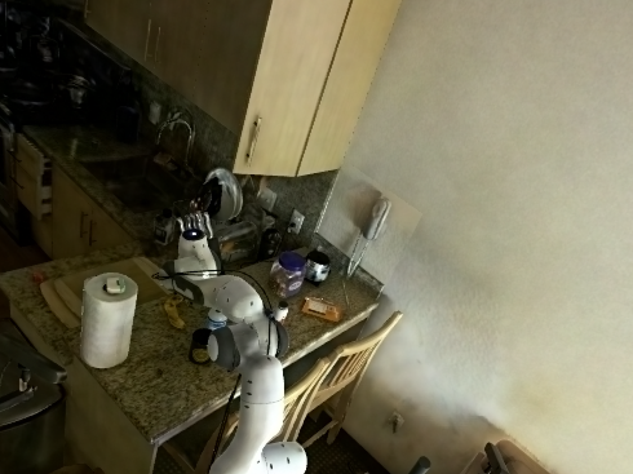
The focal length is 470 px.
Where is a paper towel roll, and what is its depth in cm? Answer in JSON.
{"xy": [101, 308], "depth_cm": 135.3}
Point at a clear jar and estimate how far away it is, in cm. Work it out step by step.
Position in the image: (279, 275)
Edge pixels: (268, 275), (300, 285)
Size in the image = sqrt((300 - 268)**2 + (285 - 275)**2) = 34 px
Physical size ~ 14.4 cm
Distance from the camera = focal length * physical size / size in the image = 470 * 14.4 / 34 = 199.1 cm
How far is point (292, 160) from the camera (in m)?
1.927
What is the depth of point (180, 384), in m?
1.552
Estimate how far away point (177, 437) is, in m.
1.774
